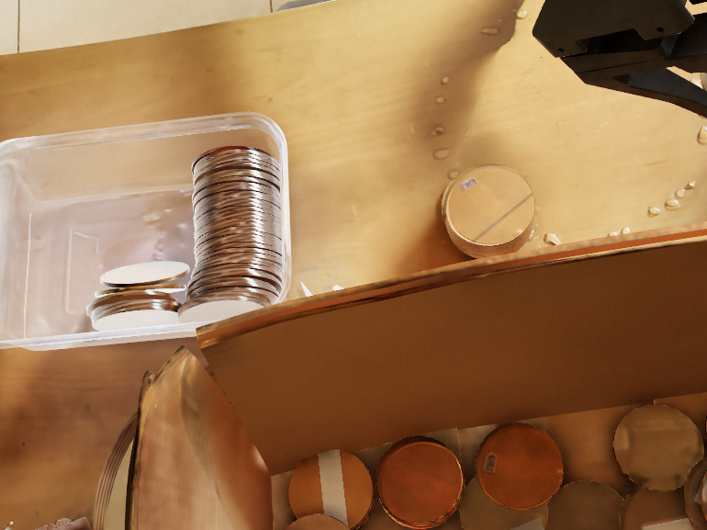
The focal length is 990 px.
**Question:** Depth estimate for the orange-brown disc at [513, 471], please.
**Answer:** 0.570 m.

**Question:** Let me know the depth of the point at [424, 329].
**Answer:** 0.472 m.

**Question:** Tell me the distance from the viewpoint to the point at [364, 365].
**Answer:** 0.495 m.

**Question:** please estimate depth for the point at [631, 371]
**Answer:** 0.541 m.

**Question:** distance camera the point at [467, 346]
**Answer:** 0.495 m.

